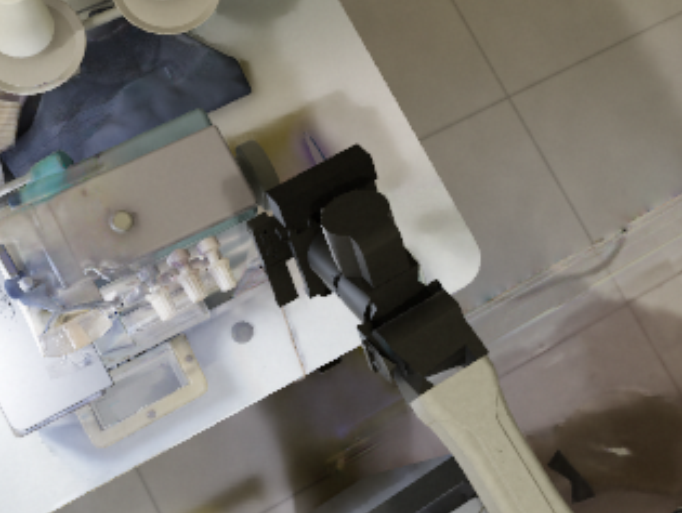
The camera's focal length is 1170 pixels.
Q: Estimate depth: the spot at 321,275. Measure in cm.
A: The spot at 321,275 sits about 103.3 cm away.
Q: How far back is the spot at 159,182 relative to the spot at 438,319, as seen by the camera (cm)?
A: Roughly 22.1 cm.
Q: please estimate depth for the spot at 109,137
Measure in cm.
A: I'd say 134.8 cm.
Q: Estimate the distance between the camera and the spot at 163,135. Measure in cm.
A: It's roughly 117.1 cm from the lens.
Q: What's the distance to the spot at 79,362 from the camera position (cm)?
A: The spot at 79,362 sits about 120.0 cm away.
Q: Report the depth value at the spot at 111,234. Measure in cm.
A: Looks like 112.8 cm.
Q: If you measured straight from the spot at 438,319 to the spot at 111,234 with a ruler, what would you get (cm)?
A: The distance is about 36.3 cm.
